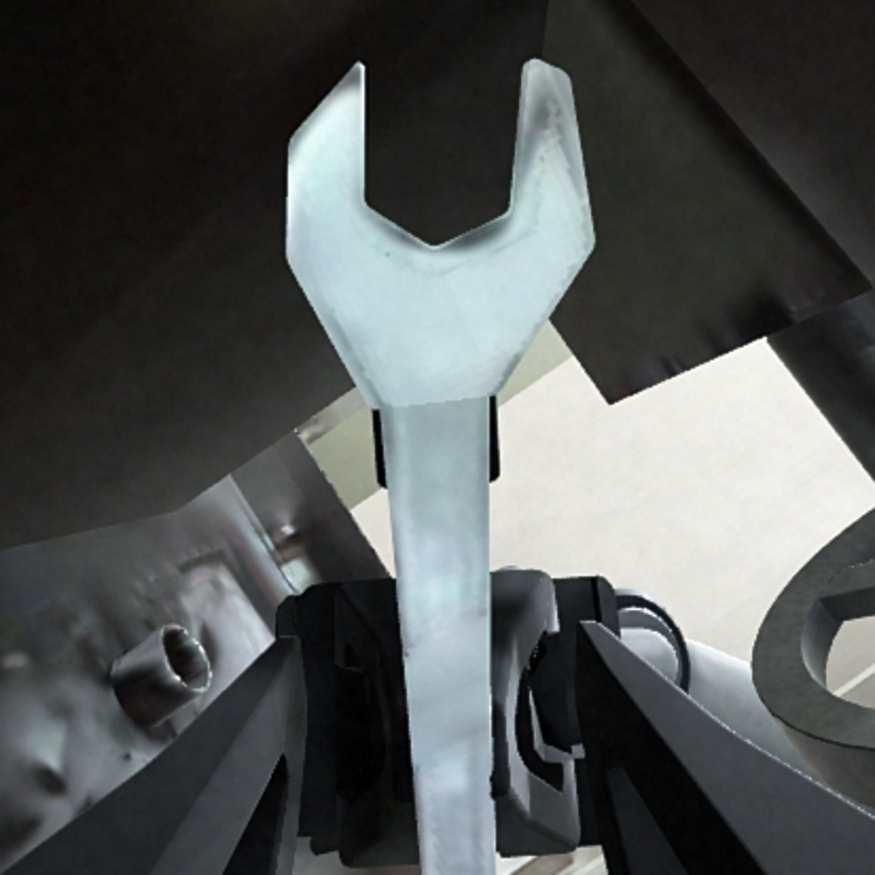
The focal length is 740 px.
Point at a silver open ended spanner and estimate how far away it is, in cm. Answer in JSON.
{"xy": [465, 333], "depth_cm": 10.5}
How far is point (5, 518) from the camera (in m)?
0.206
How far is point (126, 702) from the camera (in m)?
0.241
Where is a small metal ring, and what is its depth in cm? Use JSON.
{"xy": [176, 664], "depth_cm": 26.6}
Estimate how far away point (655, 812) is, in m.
0.072
